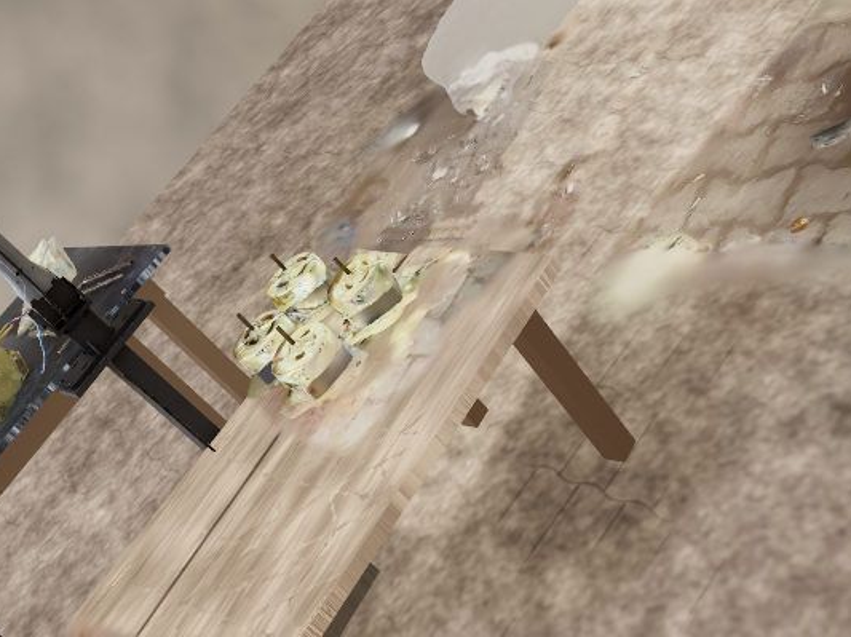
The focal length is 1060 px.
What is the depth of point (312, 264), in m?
1.979
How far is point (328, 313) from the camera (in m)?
2.001
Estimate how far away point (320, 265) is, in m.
1.992
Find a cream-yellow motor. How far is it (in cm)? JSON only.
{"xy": [377, 305], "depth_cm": 182.7}
